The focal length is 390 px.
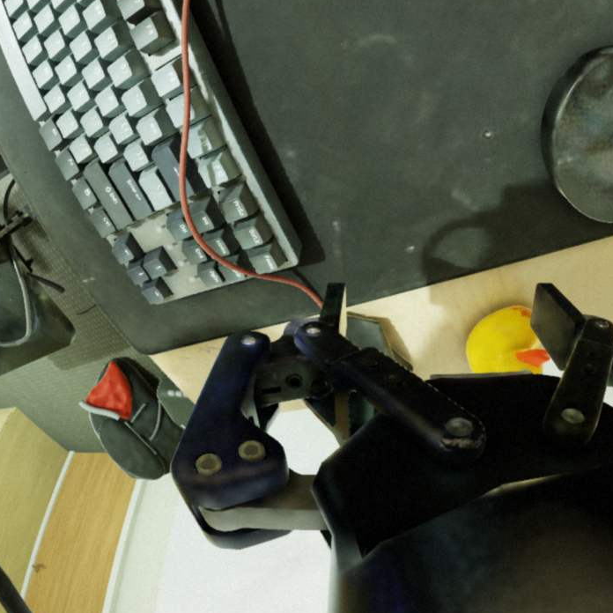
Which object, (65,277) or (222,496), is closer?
(222,496)

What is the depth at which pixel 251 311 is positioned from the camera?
31.1 centimetres

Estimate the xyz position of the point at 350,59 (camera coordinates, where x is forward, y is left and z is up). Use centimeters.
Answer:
(18.2, -1.9, 13.4)

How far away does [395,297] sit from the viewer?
28.9 centimetres

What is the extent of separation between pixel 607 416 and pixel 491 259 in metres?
0.201

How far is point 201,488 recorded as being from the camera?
6.9 centimetres

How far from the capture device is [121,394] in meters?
1.511

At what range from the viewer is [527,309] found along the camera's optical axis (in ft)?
0.886

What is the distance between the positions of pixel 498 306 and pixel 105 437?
5.480 ft

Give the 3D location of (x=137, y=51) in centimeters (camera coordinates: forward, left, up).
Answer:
(16.7, 9.9, 13.3)

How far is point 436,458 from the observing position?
0.070 m

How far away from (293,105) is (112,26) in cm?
11.5

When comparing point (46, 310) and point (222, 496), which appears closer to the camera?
point (222, 496)

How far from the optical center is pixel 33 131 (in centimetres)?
22.7

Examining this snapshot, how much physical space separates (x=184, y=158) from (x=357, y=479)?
16.6 centimetres

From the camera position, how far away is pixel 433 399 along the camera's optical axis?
0.079m

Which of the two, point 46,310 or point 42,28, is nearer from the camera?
point 42,28
